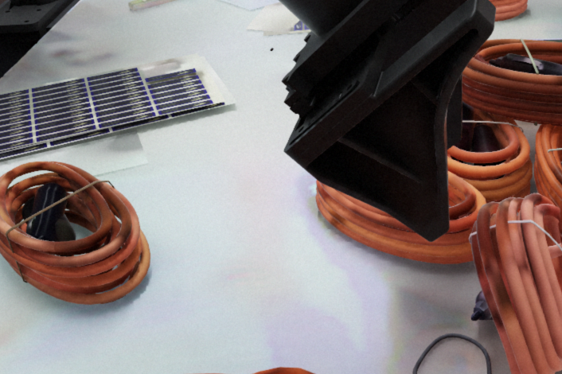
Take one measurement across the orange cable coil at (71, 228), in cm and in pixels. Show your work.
Actual size ≈ 8.6 cm
Endpoints: (17, 274), (117, 190)
Size in the image = √((117 - 17)² + (274 - 190)²) = 131 px
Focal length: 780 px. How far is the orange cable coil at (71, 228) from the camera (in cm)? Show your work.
Distance from the camera = focal length × actual size / size in the image = 780 × 8.6 / 131 = 51.2 cm
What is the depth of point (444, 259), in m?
0.519
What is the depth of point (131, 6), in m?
1.008
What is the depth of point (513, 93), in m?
0.594
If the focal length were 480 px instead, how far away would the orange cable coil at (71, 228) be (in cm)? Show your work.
Distance from the camera = focal length × actual size / size in the image = 480 × 8.6 / 131 = 31.5 cm
